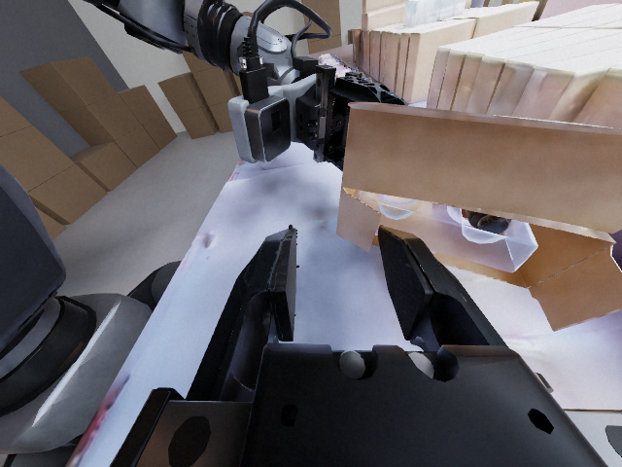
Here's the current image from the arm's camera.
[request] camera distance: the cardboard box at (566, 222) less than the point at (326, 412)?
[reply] No
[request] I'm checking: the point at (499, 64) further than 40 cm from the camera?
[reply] No
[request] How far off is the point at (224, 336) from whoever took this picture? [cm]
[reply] 5.3 cm
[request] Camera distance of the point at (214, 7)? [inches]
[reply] 8.5 in
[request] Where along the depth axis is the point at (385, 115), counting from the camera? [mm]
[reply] 61 mm
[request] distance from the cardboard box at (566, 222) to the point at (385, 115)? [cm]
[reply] 7.4 cm
